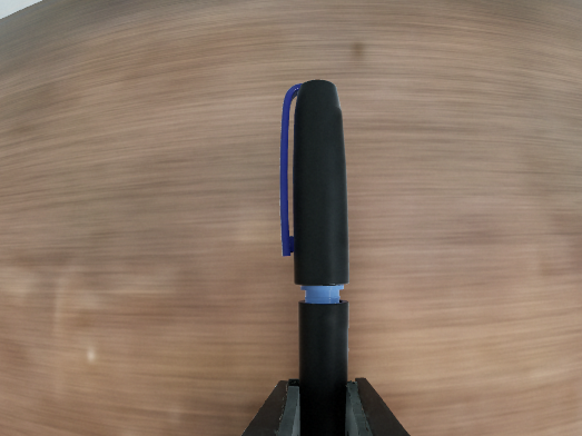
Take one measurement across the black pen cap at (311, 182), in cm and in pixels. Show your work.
Physical size ≈ 1.7 cm
Edges: (279, 183), (346, 181)
Apparent size = √((346 - 279)² + (183 - 181)²) = 67 px
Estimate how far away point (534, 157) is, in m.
0.15
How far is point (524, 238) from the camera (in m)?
0.14
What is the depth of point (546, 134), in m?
0.15
